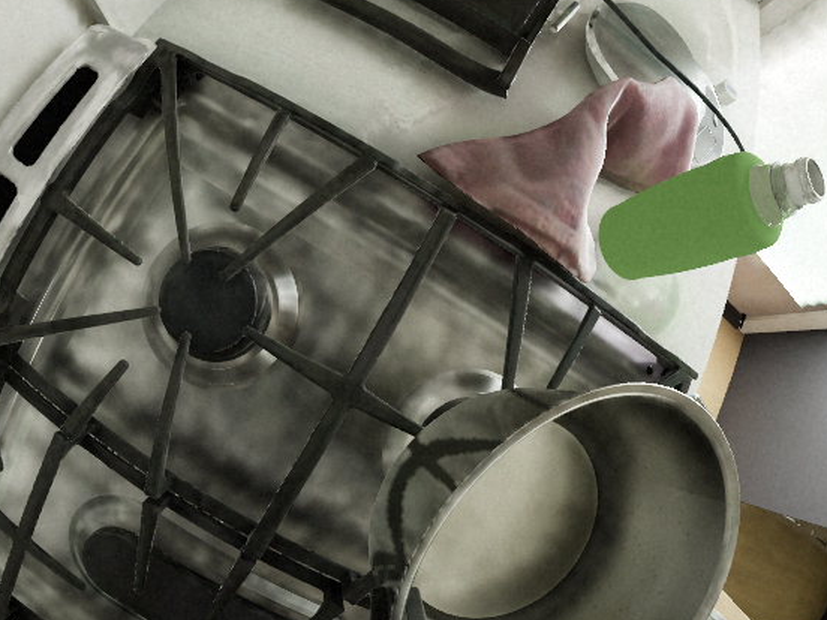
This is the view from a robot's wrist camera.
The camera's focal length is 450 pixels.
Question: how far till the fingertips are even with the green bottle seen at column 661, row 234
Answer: 8.9 centimeters

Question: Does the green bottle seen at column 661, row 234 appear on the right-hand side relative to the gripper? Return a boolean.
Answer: true

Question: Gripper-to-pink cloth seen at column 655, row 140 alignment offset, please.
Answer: 23.2 centimeters to the right, 27.5 centimeters up

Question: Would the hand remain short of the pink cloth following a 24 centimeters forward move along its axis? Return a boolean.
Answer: false

